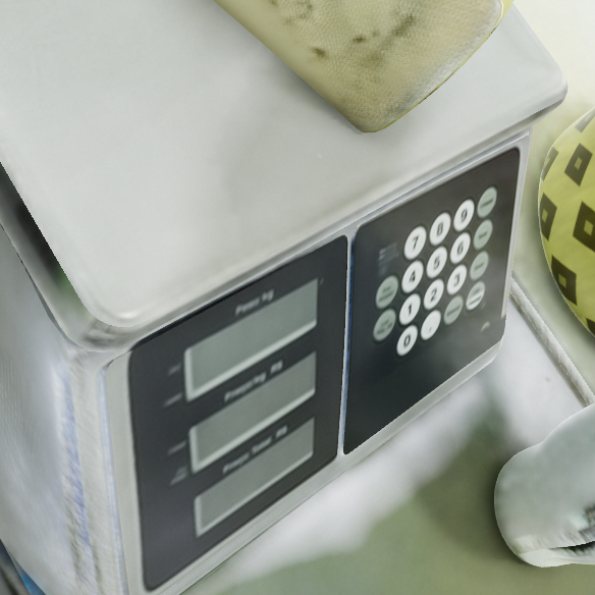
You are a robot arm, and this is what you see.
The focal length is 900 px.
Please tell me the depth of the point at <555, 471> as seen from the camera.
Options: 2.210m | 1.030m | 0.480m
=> 0.480m
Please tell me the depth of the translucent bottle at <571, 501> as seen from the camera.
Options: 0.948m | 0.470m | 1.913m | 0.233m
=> 0.470m
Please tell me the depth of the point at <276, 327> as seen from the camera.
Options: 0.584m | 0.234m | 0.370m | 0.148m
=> 0.370m
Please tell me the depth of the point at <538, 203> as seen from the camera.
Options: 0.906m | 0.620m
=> 0.620m
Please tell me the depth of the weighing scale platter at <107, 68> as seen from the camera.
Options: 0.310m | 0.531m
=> 0.310m
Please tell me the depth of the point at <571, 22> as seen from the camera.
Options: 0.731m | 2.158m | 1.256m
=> 0.731m
